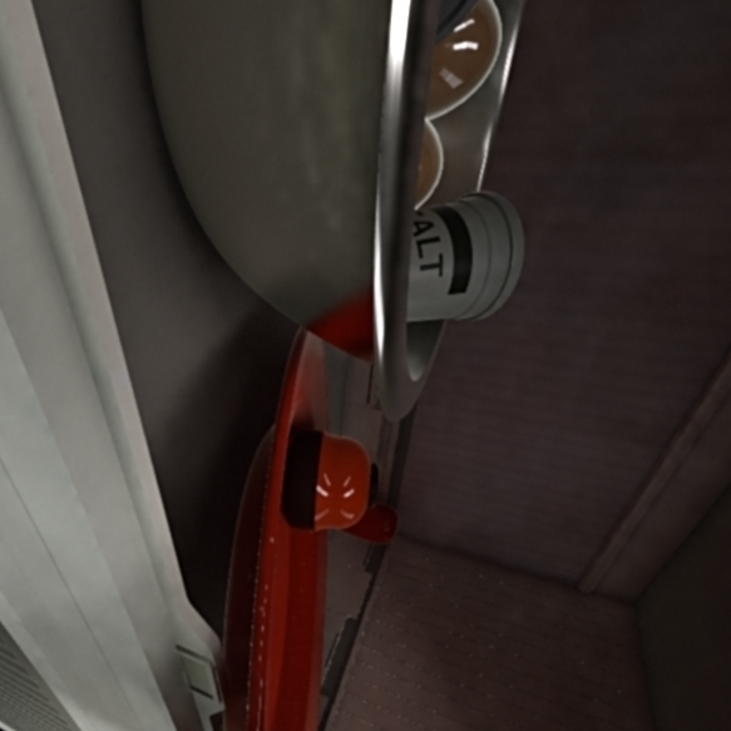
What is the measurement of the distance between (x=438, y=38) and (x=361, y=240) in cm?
4.6

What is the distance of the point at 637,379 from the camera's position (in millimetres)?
333

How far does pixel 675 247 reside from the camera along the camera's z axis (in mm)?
304

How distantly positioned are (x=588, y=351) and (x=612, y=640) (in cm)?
22.7

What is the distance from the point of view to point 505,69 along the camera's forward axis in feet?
0.73

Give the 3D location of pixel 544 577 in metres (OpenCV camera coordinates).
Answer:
(0.151, 0.194, 0.412)

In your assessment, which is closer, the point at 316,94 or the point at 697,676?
the point at 316,94

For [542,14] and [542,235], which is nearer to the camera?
[542,14]

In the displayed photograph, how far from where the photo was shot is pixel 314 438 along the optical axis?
222 millimetres

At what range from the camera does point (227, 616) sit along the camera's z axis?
0.12 m

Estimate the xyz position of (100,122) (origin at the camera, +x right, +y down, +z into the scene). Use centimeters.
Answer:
(-5.9, -5.1, 10.4)

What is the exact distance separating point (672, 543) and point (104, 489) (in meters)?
0.42

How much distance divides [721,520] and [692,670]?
0.318 ft

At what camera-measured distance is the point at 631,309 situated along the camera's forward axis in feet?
1.05

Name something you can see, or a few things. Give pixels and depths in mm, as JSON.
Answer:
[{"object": "red plate", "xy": [276, 582], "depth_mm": 221}, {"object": "small orange toy", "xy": [314, 467], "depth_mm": 210}]

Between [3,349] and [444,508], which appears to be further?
[444,508]

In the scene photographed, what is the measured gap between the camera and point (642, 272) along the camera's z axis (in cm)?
31.1

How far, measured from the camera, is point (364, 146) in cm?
8.3
